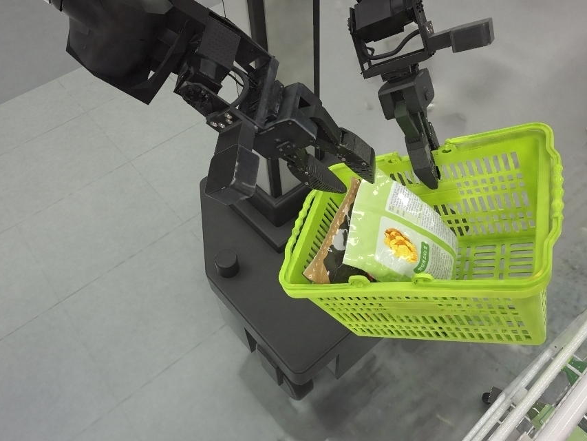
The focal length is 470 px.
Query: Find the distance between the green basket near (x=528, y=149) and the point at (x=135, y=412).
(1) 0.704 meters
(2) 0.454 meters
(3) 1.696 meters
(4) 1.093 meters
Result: (4) 1.093 meters
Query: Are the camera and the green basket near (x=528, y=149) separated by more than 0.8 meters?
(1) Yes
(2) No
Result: (2) No
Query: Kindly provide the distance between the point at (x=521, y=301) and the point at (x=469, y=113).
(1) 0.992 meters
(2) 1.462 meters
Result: (2) 1.462 meters
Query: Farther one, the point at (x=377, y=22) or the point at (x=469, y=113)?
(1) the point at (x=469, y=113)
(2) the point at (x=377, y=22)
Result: (1) the point at (x=469, y=113)
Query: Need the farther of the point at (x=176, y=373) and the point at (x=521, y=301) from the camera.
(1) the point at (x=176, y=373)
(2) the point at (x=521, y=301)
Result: (1) the point at (x=176, y=373)
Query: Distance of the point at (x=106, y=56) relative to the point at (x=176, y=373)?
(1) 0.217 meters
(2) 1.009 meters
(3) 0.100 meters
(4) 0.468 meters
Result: (2) 1.009 meters
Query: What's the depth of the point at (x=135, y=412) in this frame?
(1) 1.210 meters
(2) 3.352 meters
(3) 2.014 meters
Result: (1) 1.210 meters
